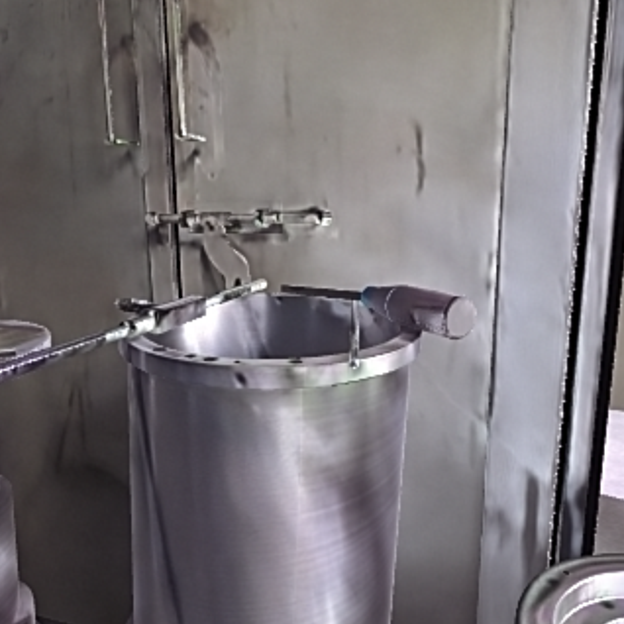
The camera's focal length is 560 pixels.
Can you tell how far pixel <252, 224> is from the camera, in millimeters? 749mm
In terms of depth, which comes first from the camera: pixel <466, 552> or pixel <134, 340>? Pixel <134, 340>
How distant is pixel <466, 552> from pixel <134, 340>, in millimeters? 571mm
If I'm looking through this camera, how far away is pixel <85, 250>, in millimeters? 808mm
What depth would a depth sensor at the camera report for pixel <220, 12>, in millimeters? 689mm
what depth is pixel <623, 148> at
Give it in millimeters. 653mm
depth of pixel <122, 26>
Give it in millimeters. 714mm
